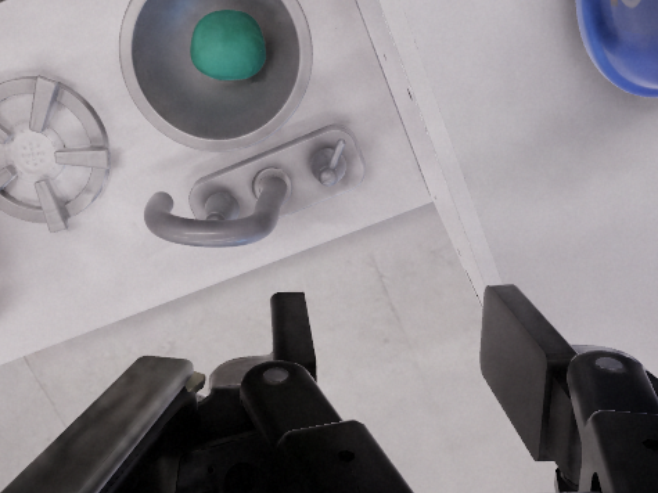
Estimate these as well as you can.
Camera-to-faucet spout near [155, 212] range? Answer in centimetres. Answer: 52.9
Point [607, 360] is how far from the faucet spout near [155, 212]? Answer in centimetres. Answer: 43.7
Looking at this photo, what's the depth of the green ball near [237, 56]? Answer in centimetres. Answer: 63.7
Next, the distance between the green ball near [237, 56] and point [112, 74]. Answer in centimetres. Answer: 10.9
